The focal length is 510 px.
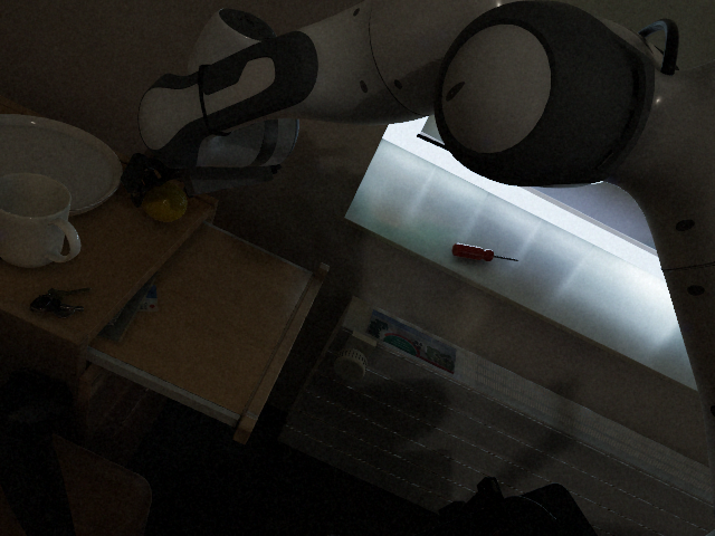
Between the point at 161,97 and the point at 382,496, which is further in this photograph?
the point at 382,496

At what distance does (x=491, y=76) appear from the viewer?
0.894 feet

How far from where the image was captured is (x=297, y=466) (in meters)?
1.439

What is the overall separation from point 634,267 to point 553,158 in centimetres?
131.2

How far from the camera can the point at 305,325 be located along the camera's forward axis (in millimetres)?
1223

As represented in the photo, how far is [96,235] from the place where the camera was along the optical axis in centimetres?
77.8

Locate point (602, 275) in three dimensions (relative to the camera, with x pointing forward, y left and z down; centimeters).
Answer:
(130.0, -61.9, 1.8)

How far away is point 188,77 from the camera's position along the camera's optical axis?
0.506 meters

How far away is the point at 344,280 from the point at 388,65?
0.747 meters

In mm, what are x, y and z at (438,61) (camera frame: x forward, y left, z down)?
(377, -59, -151)

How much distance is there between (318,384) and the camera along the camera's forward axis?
3.739 ft

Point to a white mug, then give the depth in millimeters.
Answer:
[40,227], 640 millimeters

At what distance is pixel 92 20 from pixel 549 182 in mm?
937

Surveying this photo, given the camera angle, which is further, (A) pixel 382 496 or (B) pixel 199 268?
(A) pixel 382 496

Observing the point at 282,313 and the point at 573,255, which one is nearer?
the point at 282,313

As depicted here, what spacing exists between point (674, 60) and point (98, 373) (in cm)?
71.4

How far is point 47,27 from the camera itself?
3.098ft

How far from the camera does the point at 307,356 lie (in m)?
1.282
